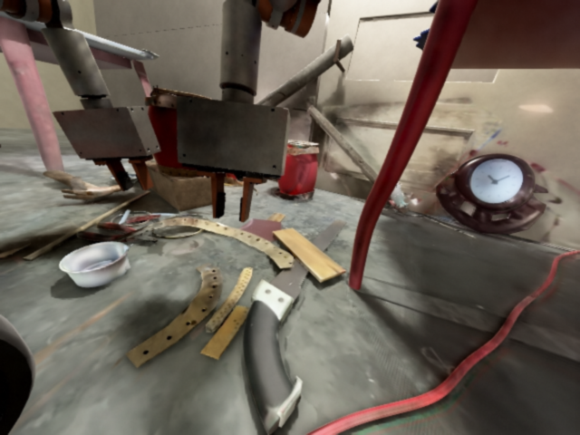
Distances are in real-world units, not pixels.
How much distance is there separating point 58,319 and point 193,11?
1508 millimetres

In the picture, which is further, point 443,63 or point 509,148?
point 509,148

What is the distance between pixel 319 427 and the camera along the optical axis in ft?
0.649

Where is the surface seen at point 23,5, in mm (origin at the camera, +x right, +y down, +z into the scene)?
(-349, -277, 250)

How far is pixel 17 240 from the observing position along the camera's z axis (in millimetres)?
406

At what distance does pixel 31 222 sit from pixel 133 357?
0.524m

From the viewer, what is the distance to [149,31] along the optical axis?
3.970 ft

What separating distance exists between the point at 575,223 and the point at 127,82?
249.3 cm

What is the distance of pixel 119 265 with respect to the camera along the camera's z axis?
338 mm

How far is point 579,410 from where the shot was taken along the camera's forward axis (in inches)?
9.51

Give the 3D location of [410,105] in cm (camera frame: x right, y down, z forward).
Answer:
(16.8, -15.6, 26.8)

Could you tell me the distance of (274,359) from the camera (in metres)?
0.234

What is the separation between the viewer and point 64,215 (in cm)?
51.5

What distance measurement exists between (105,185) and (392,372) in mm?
1027

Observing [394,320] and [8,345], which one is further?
[394,320]

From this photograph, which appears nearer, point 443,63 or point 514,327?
point 443,63

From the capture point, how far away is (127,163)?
105.2 cm
